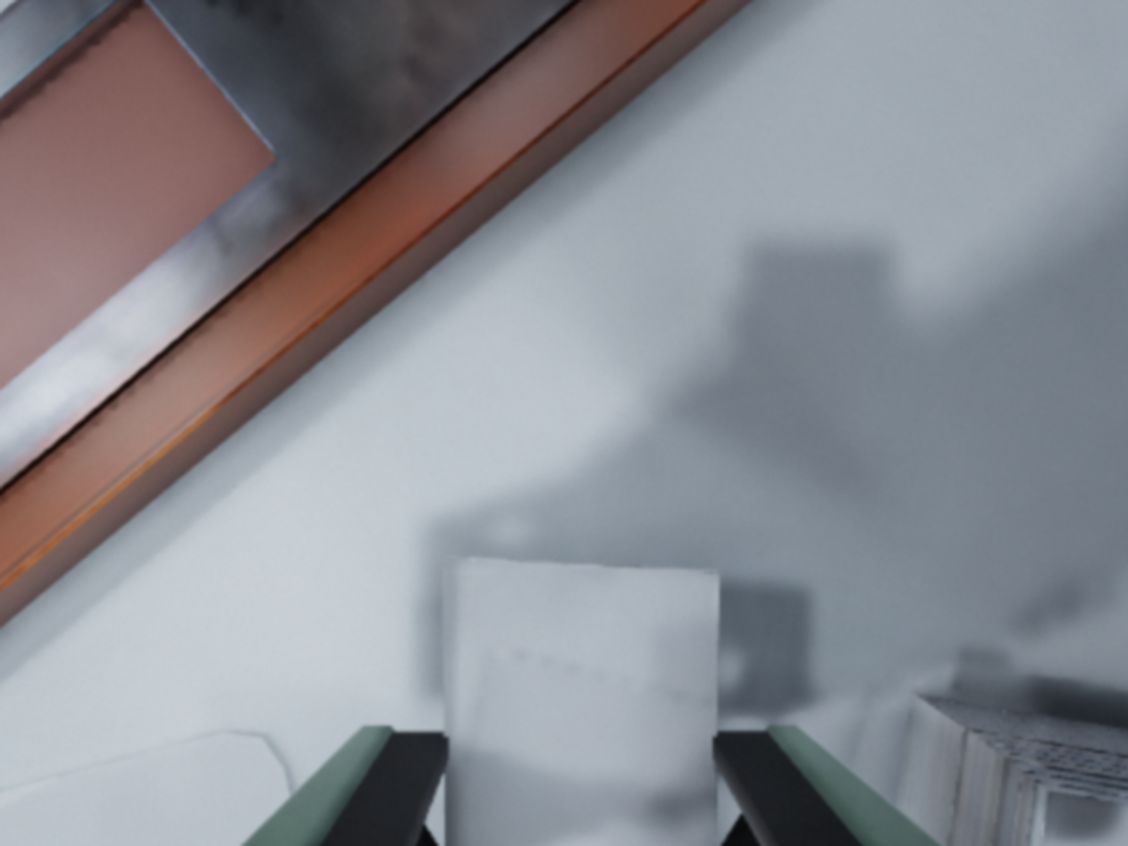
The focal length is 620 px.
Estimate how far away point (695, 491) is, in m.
0.12
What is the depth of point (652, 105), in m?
0.12
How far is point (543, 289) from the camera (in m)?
0.12
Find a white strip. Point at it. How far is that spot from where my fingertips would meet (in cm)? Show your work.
Where the fingertips would meet: at (580, 810), depth ≈ 8.1 cm
White strip: at (529, 665), depth ≈ 7.8 cm
Forward = object depth - fingertip depth = 7.8 - 8.1 = -0.3 cm
Right of the fingertips ≈ -0.6 cm
Down from the fingertips ≈ -2.0 cm
Straight-line distance = √(forward² + right² + down²) = √((-0.3)² + (-0.6)² + (-2.0)²) = 2.1 cm
